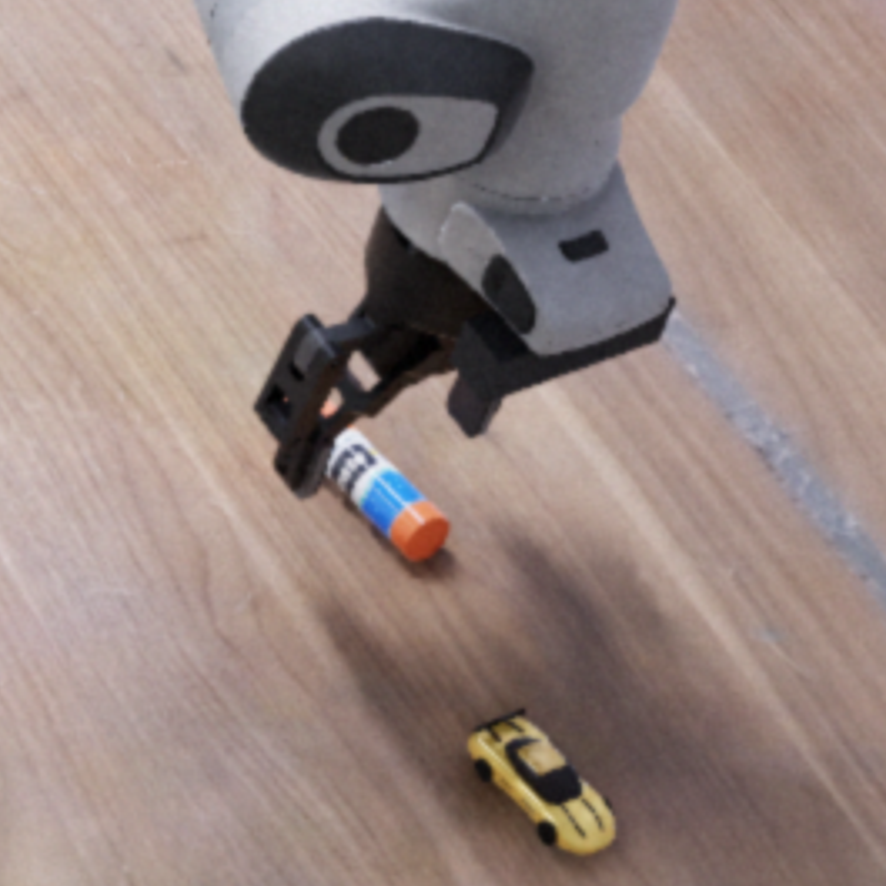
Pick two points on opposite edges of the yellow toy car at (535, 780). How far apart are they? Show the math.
Real span: about 7.3 cm
Edge pixels: (484, 725), (598, 848)
Span in pixels = sqrt((598 - 484)^2 + (848 - 725)^2) = 168 px
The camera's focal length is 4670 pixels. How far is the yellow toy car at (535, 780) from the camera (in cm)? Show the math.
Distance = focal length * real span / span in pixels = 4670 * 7.3 / 168 = 202.9 cm
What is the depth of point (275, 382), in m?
1.948
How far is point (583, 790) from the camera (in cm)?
192.9
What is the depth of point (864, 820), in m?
1.945
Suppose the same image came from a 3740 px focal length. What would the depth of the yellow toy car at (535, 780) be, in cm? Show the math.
Distance = focal length * real span / span in pixels = 3740 * 7.3 / 168 = 162.5 cm
